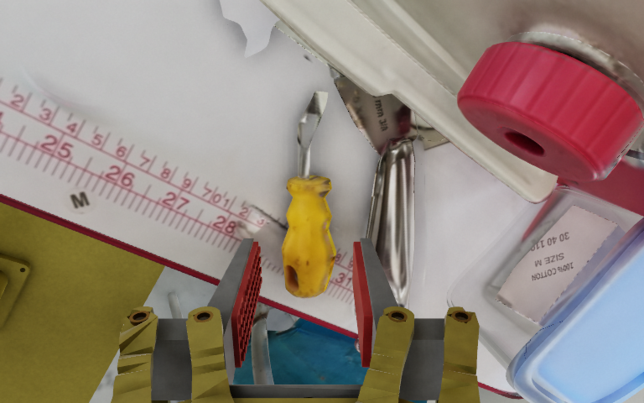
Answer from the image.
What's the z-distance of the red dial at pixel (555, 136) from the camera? 10.8 cm
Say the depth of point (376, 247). 23.9 cm
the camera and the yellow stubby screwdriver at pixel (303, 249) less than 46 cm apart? yes
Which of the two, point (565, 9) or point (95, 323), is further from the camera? point (95, 323)
